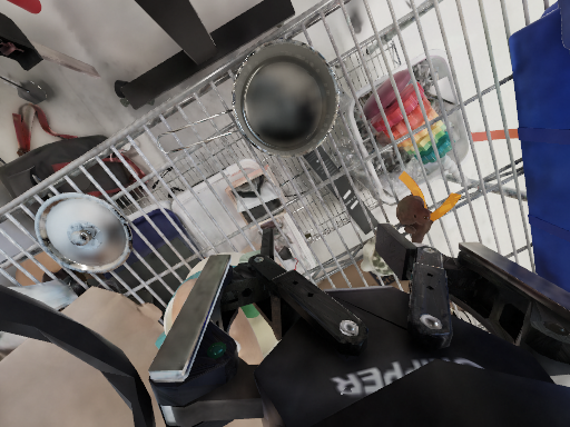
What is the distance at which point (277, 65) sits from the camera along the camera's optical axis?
220mm

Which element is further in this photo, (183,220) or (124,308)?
(183,220)

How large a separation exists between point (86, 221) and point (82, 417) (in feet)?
0.64

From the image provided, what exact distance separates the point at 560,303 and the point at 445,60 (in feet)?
2.62

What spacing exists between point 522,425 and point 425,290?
56mm

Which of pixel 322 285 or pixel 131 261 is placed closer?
pixel 131 261

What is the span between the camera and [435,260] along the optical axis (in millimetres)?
110

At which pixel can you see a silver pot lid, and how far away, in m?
[81,217], 0.248 m

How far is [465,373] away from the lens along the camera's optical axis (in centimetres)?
3.9

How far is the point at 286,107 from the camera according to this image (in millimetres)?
232

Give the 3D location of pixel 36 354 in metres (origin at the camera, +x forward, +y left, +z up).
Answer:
(0.213, 0.230, -0.130)

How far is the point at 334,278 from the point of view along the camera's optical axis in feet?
3.72

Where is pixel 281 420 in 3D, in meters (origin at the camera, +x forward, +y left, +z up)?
(0.055, 0.001, -0.050)

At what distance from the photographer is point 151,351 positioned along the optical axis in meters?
0.29

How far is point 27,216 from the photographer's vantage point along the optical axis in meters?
0.83

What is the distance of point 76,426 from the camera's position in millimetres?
221

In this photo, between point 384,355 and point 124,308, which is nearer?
point 384,355

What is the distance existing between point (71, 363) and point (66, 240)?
12.6cm
